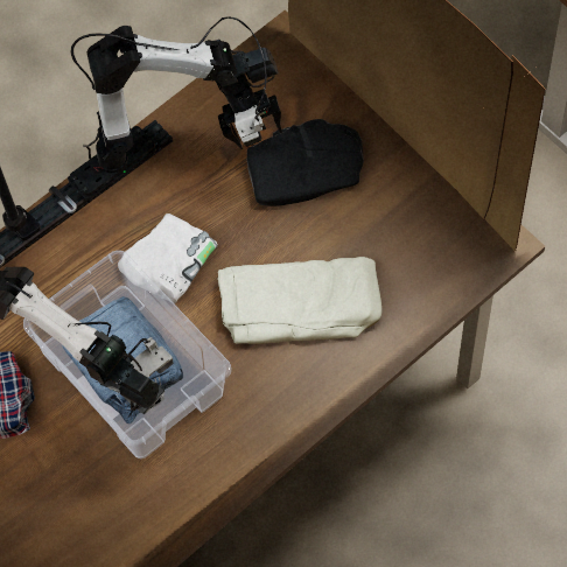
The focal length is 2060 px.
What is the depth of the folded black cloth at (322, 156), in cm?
479.5
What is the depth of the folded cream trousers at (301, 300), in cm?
448.3
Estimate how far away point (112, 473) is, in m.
4.355
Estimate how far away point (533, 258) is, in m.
4.581
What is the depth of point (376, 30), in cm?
443.3
